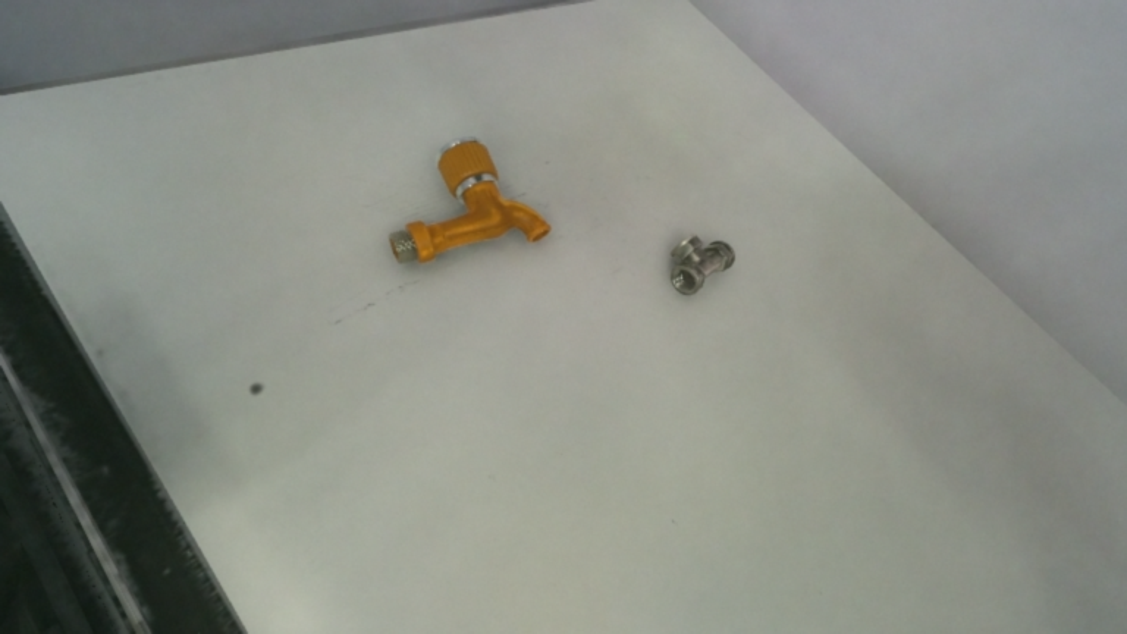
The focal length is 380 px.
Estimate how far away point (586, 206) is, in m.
0.318
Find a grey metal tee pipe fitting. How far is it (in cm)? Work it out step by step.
Position in the image: (690, 251)
Edges: (670, 281), (723, 240)
Size in pixels = √((723 - 670)² + (281 - 240)²) = 67 px
Real size ≈ 5.7 cm
Distance from the camera = focal length · real size / size in pixels = 380 · 5.7 / 67 = 32.3 cm
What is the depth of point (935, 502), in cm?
29.4
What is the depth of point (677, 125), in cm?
40.5
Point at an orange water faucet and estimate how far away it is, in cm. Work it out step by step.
Position in the image: (468, 160)
Edges: (452, 139), (472, 243)
Size in pixels = √((472 - 452)² + (243 - 139)²) = 106 px
Real size ≈ 7.1 cm
Distance from the camera = focal length · real size / size in pixels = 380 · 7.1 / 106 = 25.5 cm
